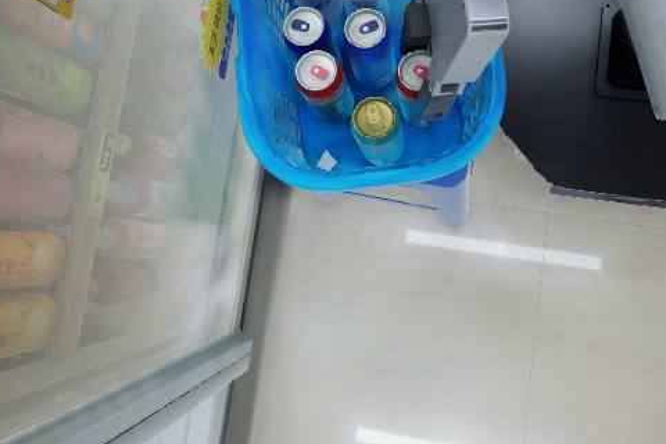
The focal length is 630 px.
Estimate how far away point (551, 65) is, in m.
1.162
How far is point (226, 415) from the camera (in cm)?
108.5
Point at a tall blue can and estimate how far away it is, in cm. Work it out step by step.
Location: (378, 46)
Edge pixels: (347, 51), (392, 45)
Size in the image = √((392 − 347)² + (51 − 45)²) = 45 px
True size ≈ 6.2 cm
Depth = focal length × true size / size in the image = 630 × 6.2 / 45 = 86.8 cm
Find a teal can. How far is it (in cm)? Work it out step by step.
Location: (385, 120)
Edge pixels: (352, 131), (402, 131)
Size in the image = 402 − 352 = 50 px
True size ≈ 6.5 cm
Depth = focal length × true size / size in the image = 630 × 6.5 / 50 = 81.9 cm
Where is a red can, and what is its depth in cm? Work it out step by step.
Location: (329, 107)
Edge pixels: (303, 97), (345, 77)
Size in the image = √((345 − 303)² + (97 − 77)²) = 47 px
True size ≈ 6.2 cm
Depth = focal length × true size / size in the image = 630 × 6.2 / 47 = 83.1 cm
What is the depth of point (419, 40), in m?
0.700
